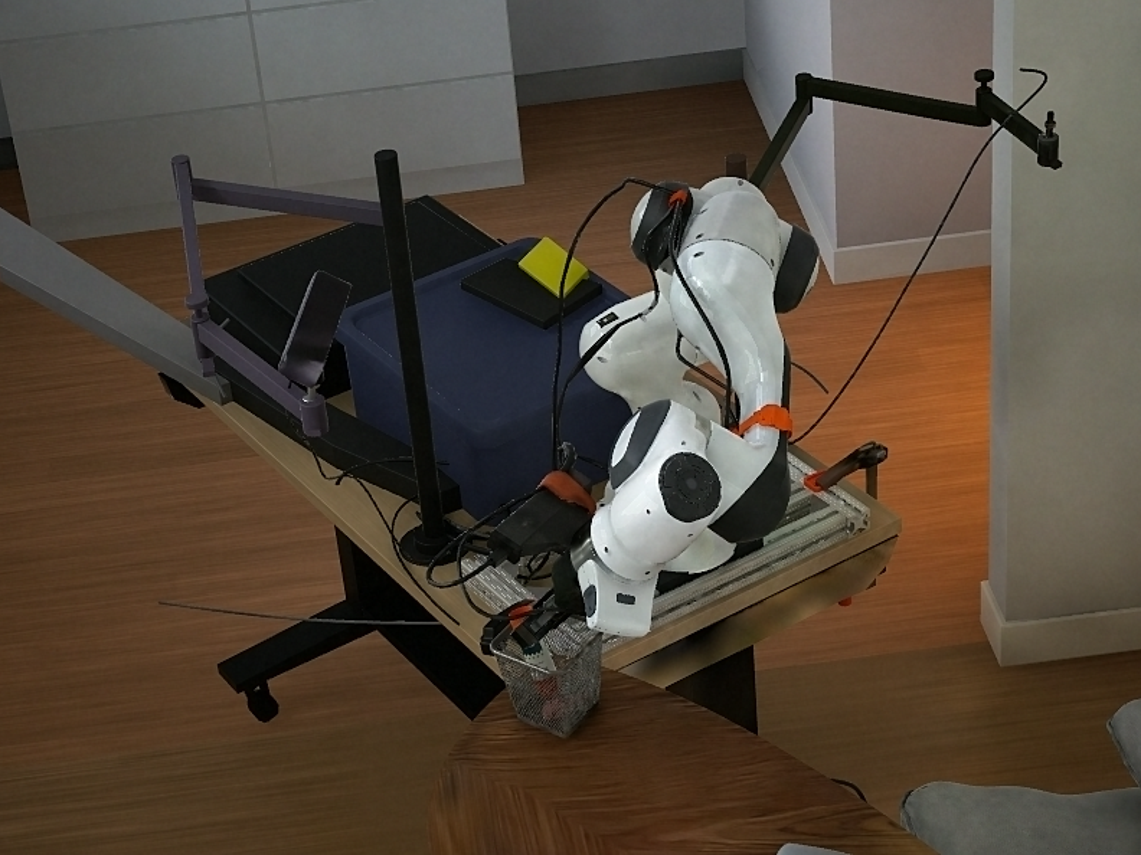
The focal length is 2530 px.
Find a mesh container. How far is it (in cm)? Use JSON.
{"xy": [523, 703], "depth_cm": 279.6}
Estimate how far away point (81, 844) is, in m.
4.208
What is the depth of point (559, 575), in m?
2.623
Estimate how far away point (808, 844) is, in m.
2.578
